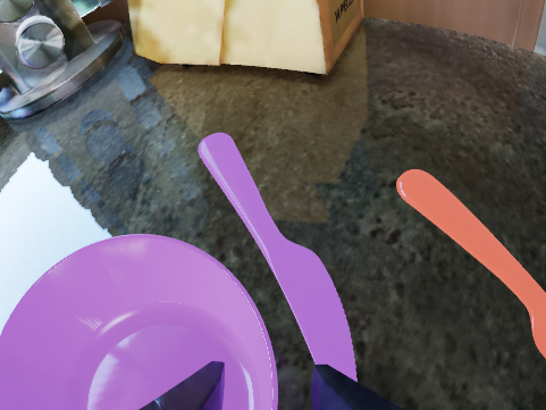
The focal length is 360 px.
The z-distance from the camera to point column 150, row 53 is 29.0 centimeters.
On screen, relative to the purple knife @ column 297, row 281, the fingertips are lower.
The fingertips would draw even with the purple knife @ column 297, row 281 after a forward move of 5.8 centimeters.
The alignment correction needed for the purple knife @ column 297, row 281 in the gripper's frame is 1.5 centimeters right and 1.6 centimeters up.
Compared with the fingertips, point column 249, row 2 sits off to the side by 0.7 centimeters left.
